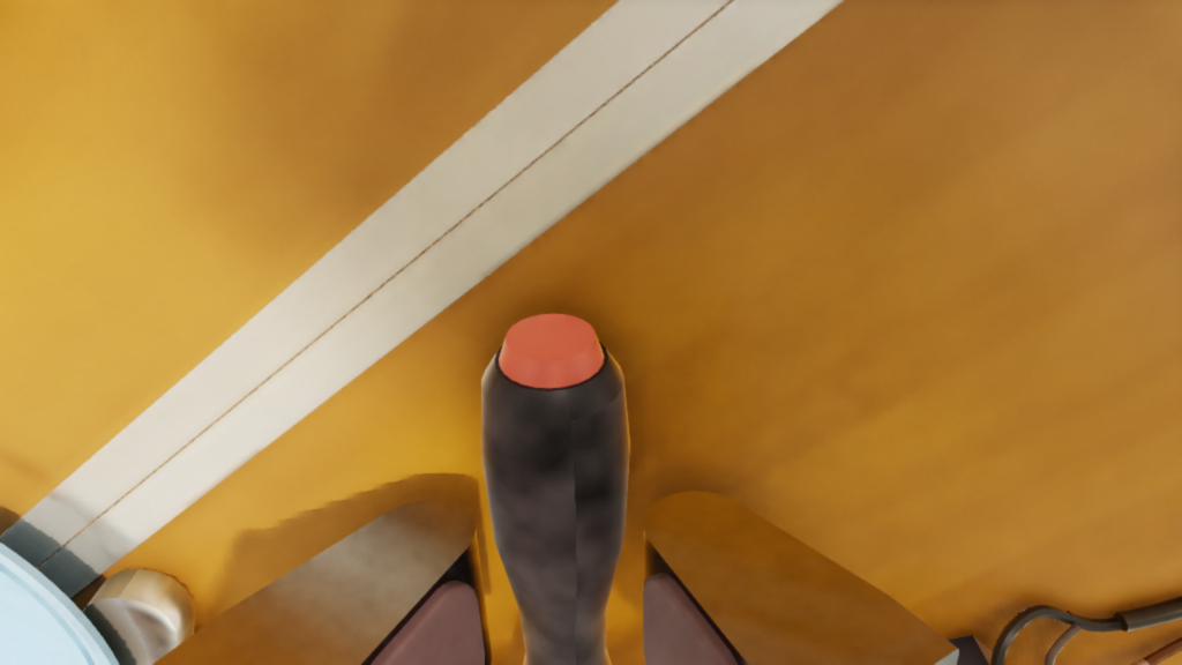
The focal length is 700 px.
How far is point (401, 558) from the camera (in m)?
0.125
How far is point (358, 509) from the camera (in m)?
0.164
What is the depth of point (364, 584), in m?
0.119
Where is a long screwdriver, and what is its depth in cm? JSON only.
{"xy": [569, 461], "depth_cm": 10.7}
